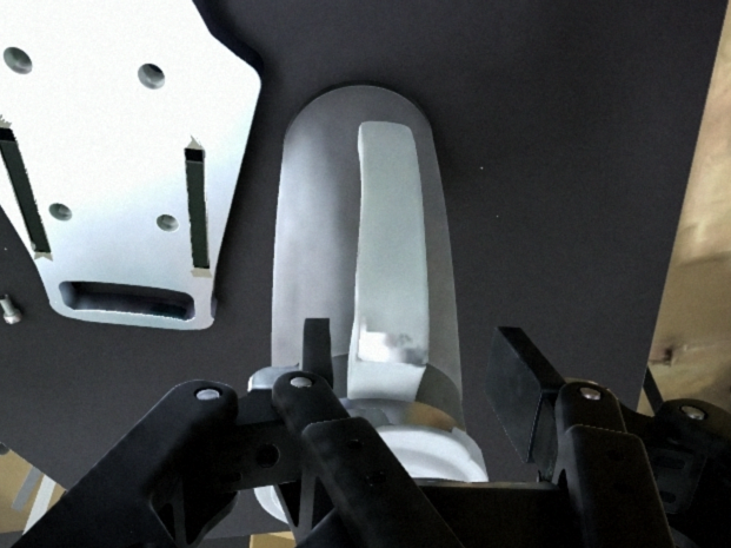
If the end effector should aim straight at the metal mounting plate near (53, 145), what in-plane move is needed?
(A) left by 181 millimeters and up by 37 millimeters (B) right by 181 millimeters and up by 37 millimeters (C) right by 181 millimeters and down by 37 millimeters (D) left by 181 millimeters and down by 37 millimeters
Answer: A
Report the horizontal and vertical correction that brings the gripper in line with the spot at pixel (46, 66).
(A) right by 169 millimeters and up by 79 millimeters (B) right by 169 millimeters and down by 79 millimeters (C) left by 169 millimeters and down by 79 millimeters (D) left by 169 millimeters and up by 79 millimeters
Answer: D
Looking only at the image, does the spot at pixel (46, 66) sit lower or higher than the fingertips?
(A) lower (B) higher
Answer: B
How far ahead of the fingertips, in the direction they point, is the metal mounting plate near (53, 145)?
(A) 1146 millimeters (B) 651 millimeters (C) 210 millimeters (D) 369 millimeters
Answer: C
